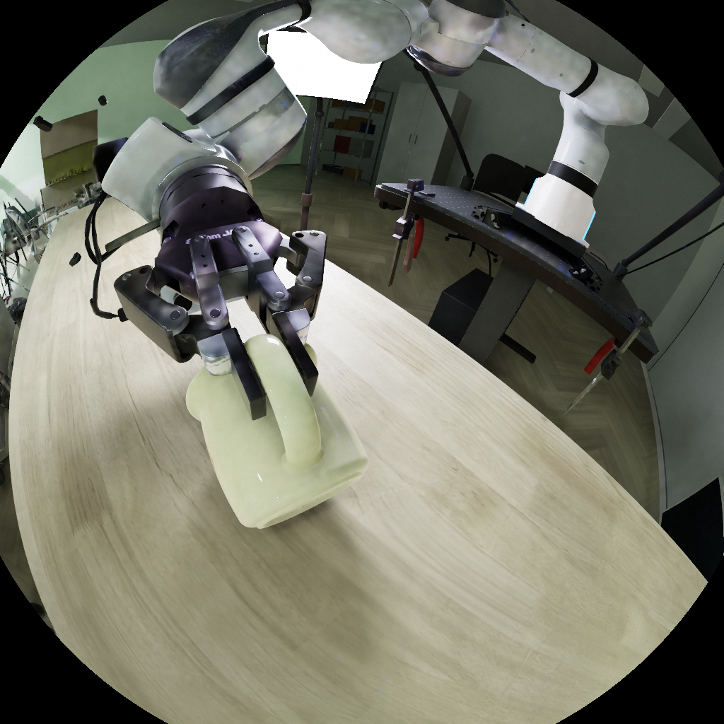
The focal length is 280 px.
Operator: Tell me how far into the scene the tripod stand at (x=307, y=205) sits, measured from the camera.
Robot: I'd estimate 76.5 cm.
Operator: Tell me how far into the scene the spot at (x=344, y=315) sits, measured from the camera.
Robot: I'd estimate 34.4 cm.
Operator: Tell me how far into the scene the spot at (x=234, y=185) sits, measured from the camera.
Robot: I'd estimate 14.6 cm.
Operator: Tell me how far into the scene the spot at (x=384, y=414) sits, measured from the camera.
Robot: I'd estimate 25.4 cm.
Operator: Tell me how far into the scene the spot at (x=473, y=426) sits, measured from the camera.
Robot: I'd estimate 26.3 cm.
Operator: Tell me how far into the scene the spot at (x=222, y=466) sits, measured from the camera.
Robot: I'd estimate 12.4 cm.
Operator: How far back from the lens is the spot at (x=315, y=433)?
Robot: Looks like 10.9 cm.
Operator: what depth is the spot at (x=250, y=454) at
Robot: Its depth is about 11.9 cm.
